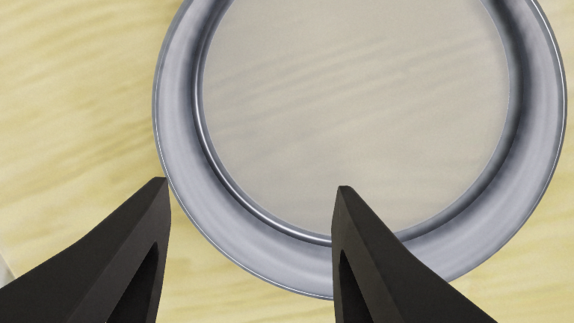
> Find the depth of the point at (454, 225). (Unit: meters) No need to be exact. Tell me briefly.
The point at (454, 225) appears at a camera distance of 0.22 m.
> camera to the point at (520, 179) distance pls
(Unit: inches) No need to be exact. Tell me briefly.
Seen from the camera, the point at (520, 179) lies at a depth of 8 in.
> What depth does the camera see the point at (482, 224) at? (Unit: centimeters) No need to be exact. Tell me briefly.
Relative to the camera, the point at (482, 224) sits at a depth of 21 cm.
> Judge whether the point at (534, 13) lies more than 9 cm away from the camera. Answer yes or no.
Yes.
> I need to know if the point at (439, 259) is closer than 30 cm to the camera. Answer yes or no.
Yes.
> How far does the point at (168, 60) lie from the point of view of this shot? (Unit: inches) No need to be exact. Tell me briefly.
The point at (168, 60) is at a depth of 7 in.
